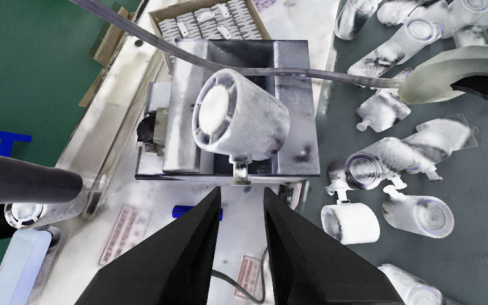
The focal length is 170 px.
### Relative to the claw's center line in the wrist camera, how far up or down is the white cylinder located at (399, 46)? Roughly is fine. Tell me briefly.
Roughly 4in up.

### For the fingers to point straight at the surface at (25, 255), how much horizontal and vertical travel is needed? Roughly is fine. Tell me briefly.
Correction is 11in to the left and 5in down.

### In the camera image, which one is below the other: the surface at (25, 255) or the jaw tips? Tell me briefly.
The surface at (25, 255) appears below the jaw tips in the camera image.

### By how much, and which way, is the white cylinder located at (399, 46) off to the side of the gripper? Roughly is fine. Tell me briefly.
Estimate: 11in to the right.

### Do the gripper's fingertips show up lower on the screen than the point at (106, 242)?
No.

